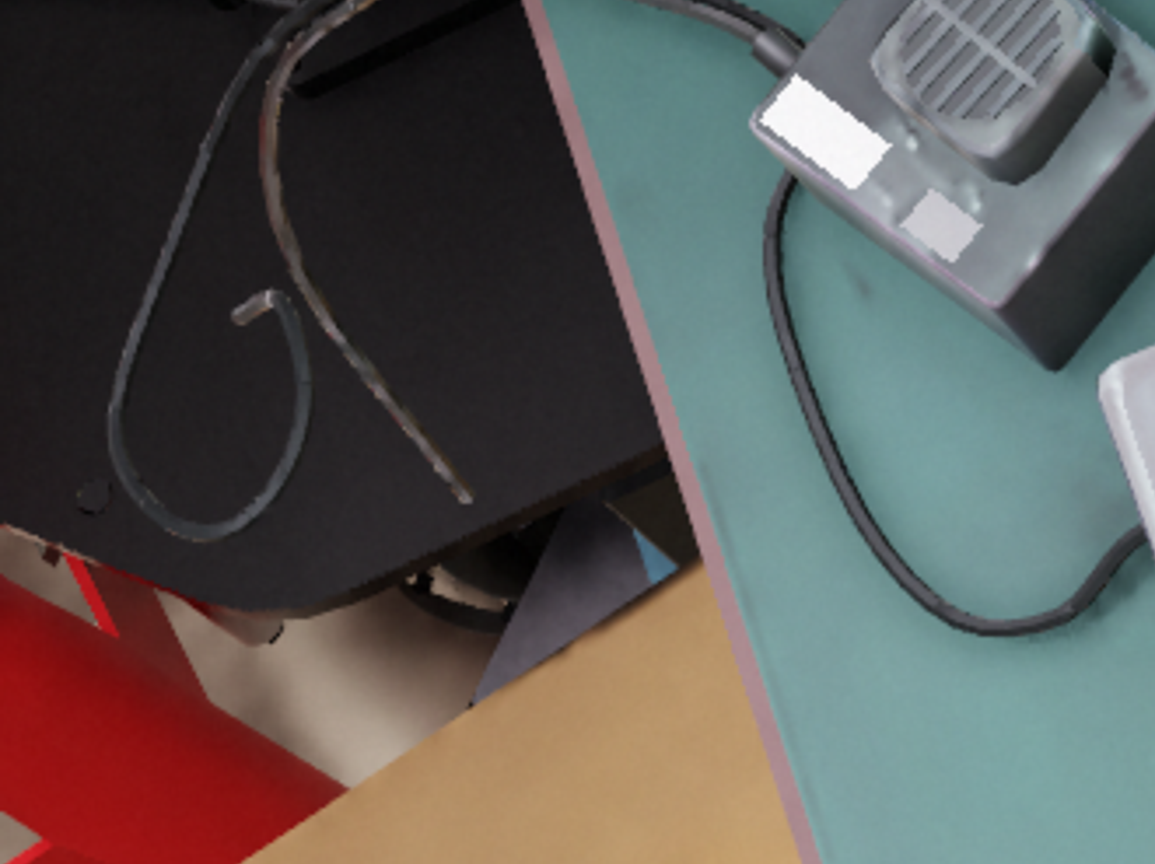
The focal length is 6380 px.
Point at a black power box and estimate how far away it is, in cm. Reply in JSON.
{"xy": [1037, 222], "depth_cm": 139.5}
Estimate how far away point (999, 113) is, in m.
1.389
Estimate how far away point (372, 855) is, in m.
1.842
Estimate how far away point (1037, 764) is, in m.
1.388
